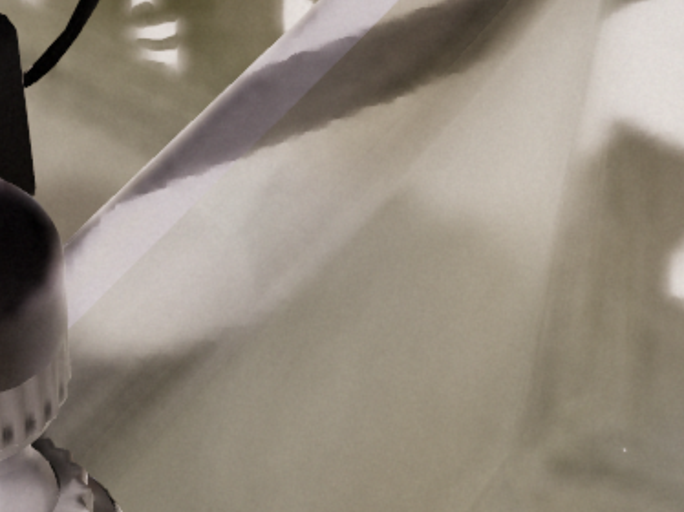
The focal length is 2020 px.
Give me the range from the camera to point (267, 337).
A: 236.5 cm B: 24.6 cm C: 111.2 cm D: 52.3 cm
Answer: D
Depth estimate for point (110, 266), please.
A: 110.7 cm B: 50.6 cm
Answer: B
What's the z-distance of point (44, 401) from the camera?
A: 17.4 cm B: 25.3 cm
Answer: B
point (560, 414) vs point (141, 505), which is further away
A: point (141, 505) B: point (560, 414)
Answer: B
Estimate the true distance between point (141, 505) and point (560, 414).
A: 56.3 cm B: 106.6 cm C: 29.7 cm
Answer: C
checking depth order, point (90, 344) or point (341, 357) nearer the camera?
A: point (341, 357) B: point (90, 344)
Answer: B
